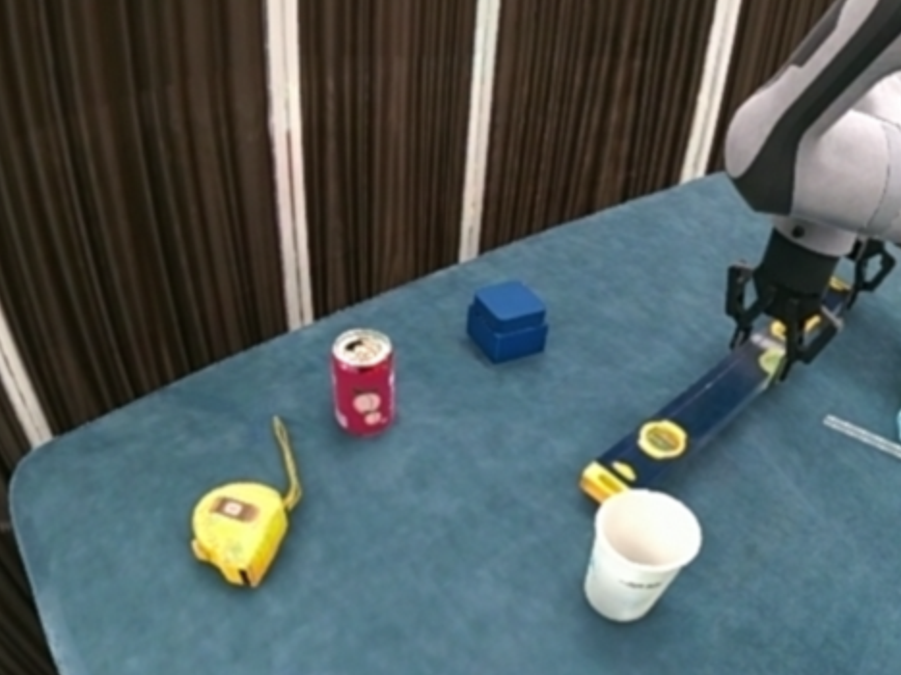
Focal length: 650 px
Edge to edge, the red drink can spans 5.1 cm.
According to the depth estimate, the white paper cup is 45.6 cm from the camera.
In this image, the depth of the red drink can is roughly 54.1 cm.
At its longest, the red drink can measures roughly 9.3 cm.
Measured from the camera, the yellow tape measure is 46.0 cm away.
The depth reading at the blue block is 63.6 cm.
